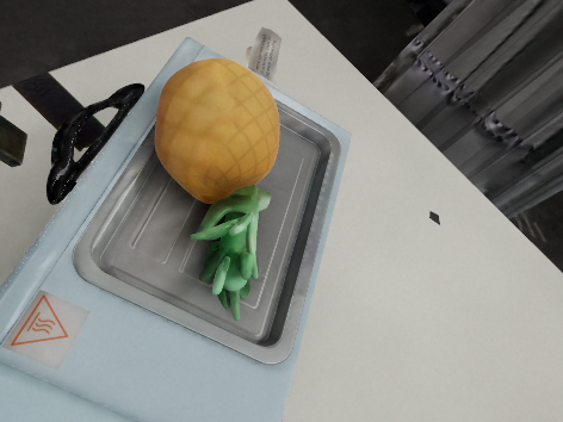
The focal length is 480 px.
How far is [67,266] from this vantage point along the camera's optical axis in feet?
0.906

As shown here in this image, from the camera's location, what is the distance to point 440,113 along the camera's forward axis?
80.18 inches

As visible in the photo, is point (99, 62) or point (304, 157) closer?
point (304, 157)

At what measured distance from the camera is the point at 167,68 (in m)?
0.394

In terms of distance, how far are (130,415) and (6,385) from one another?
6.3 cm

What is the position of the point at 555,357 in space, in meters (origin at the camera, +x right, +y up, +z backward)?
(0.427, -0.228, -0.767)

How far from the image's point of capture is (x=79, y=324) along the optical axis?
26.3cm

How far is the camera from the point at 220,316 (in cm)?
31.4

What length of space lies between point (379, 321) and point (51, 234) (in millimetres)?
460

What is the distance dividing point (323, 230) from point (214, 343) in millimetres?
134

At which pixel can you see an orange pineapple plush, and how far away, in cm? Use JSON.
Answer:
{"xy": [198, 150], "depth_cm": 29.5}

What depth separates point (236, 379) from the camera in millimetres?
290

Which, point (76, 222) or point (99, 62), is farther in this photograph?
point (99, 62)

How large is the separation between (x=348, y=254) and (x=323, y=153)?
10.34 inches

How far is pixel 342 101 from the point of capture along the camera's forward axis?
84.1 cm

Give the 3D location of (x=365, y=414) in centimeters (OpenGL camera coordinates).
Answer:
(9.6, -23.2, -55.7)

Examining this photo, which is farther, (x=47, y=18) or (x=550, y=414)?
(x=47, y=18)

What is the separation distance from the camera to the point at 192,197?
35.0 cm
